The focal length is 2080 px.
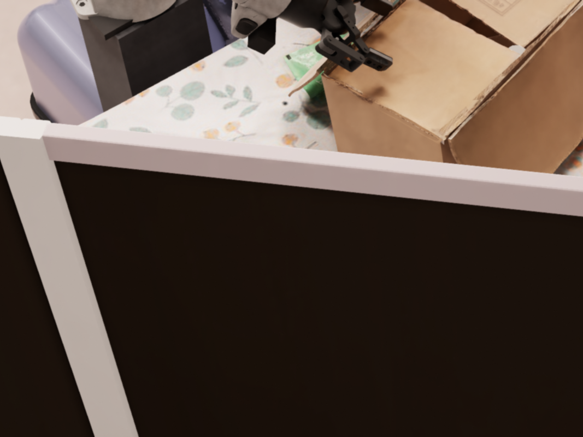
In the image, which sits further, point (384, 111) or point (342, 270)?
point (384, 111)

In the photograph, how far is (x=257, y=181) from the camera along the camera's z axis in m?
1.535

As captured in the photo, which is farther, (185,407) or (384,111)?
(384,111)

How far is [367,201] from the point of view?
5.038 ft

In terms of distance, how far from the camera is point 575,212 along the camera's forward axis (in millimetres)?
1486

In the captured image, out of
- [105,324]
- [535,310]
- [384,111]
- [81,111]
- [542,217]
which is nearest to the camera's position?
[542,217]

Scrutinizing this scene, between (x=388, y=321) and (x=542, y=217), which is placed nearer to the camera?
(x=542, y=217)

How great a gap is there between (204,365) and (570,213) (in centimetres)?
41.6

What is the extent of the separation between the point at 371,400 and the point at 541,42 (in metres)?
0.990

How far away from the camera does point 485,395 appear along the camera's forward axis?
172.1 cm

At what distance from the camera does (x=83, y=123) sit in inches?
112.22

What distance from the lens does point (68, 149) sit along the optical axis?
1.551 meters

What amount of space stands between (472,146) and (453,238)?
3.462ft

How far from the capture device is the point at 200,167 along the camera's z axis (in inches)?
60.47

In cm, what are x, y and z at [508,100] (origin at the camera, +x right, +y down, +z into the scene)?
(27.3, -14.8, 261.8)

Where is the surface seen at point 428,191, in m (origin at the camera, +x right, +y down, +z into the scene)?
(0.098, -0.019, 1.502)

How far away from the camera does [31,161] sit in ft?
5.147

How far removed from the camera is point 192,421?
73.21 inches

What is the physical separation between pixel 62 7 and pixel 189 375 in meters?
1.796

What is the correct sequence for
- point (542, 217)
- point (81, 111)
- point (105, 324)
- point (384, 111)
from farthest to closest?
point (81, 111) → point (384, 111) → point (105, 324) → point (542, 217)

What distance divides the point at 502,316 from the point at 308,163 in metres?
0.224

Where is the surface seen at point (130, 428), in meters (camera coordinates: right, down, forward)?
(-0.145, 0.190, 1.879)

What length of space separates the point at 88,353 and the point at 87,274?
11.4 centimetres
